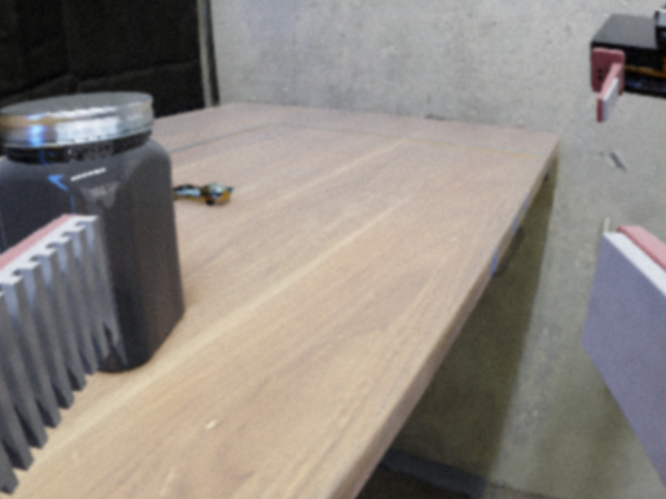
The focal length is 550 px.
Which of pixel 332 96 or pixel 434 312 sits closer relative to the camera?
pixel 434 312

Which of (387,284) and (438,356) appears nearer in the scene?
(438,356)

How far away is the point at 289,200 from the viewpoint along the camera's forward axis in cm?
53.5

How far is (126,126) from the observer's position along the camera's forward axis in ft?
0.780

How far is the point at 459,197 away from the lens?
0.552 m

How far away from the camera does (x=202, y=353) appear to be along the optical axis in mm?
285

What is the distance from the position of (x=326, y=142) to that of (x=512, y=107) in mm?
394

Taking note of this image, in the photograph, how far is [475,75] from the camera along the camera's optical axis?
0.979 metres

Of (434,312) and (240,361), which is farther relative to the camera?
(434,312)

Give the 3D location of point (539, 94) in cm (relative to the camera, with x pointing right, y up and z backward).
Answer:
(37.8, 28.2, -93.4)

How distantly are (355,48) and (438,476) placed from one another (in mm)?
1011

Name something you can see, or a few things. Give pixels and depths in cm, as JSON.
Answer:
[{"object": "silver jar lid", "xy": [91, 112], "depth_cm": 22.2}]

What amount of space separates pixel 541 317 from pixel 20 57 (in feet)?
3.543

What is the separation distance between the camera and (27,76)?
773 mm

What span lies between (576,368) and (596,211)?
344mm

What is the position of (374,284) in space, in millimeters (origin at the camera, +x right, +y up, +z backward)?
(28, -23, -366)

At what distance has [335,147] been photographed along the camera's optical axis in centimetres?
77.0

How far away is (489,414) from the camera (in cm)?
119.9
